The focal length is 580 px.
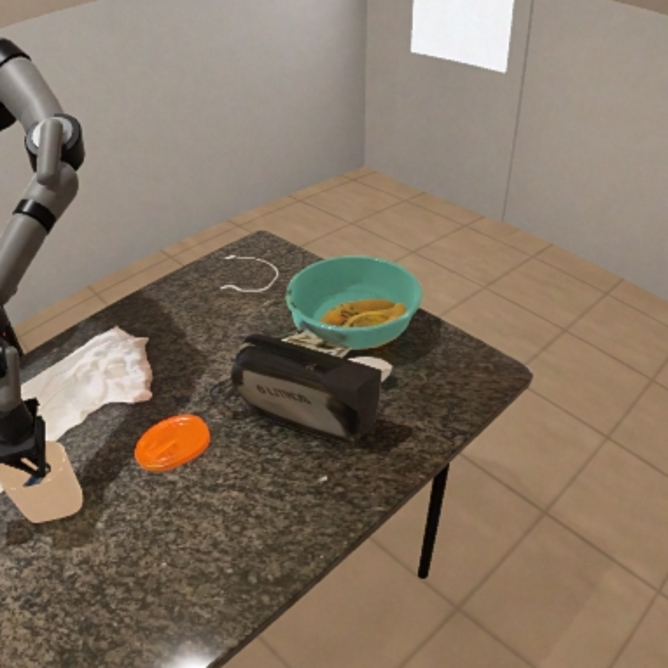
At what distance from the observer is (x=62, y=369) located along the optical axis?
3.565ft

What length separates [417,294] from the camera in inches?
42.71

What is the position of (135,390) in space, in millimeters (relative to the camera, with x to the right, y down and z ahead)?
(-367, 97, 1018)

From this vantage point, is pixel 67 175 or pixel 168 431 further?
pixel 168 431

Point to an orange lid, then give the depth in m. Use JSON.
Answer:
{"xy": [187, 434], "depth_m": 0.933}

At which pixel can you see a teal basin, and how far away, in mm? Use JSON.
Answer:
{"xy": [326, 277], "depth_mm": 1224}

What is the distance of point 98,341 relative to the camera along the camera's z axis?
1150 millimetres

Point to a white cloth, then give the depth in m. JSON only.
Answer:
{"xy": [118, 375], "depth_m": 1.050}

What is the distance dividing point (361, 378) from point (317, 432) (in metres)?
0.14

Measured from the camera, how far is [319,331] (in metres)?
1.04

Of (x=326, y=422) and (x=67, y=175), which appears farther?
(x=326, y=422)

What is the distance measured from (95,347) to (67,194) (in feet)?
1.51

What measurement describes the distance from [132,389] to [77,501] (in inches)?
10.22

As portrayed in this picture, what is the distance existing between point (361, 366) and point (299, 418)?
0.14m

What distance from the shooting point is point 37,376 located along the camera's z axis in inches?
42.37

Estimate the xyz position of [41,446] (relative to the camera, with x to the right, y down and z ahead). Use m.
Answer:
(-0.411, 0.144, 0.721)

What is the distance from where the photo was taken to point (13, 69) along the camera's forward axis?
30.14 inches

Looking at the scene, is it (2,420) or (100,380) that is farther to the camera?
(100,380)

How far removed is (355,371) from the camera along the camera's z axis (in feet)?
2.81

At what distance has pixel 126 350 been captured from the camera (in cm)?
111.0

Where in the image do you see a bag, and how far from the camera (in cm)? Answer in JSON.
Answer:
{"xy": [343, 389], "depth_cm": 83.7}
